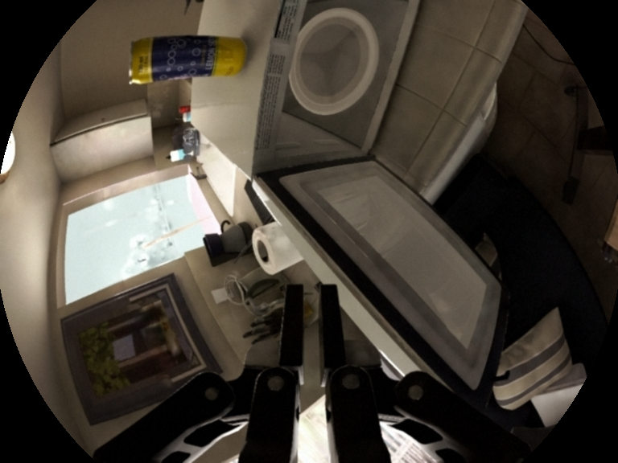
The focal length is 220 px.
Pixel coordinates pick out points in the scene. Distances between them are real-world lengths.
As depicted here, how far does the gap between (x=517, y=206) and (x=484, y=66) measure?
0.613 meters

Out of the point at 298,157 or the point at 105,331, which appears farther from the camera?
the point at 105,331

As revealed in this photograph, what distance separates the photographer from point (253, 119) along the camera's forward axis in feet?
0.776

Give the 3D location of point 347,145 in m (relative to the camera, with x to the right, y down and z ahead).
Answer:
(0.079, -0.177, 0.420)

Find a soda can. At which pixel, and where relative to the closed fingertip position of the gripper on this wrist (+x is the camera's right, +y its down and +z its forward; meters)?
[199, 53], offset (-0.125, -0.231, 0.069)

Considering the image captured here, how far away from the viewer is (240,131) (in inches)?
10.64

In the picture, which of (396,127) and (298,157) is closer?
(298,157)

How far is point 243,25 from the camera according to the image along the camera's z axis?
0.187 meters

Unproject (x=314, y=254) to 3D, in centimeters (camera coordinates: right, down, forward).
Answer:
(0.5, 2.4, 22.5)

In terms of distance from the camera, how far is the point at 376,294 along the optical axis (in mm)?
204

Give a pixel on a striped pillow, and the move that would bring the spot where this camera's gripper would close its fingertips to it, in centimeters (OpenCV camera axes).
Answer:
(520,352), offset (85.9, 46.3, 38.1)

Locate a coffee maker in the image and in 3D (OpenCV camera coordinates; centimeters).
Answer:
[220,248], at (-42.7, 8.4, 98.8)

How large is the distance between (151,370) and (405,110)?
4.029 ft

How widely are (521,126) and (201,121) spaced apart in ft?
4.605

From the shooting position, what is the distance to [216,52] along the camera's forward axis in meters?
0.174

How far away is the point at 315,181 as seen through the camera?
1.008ft

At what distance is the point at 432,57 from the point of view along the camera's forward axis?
0.897 feet

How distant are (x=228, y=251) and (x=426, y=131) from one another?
0.976 meters

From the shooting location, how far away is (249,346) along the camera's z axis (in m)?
0.846
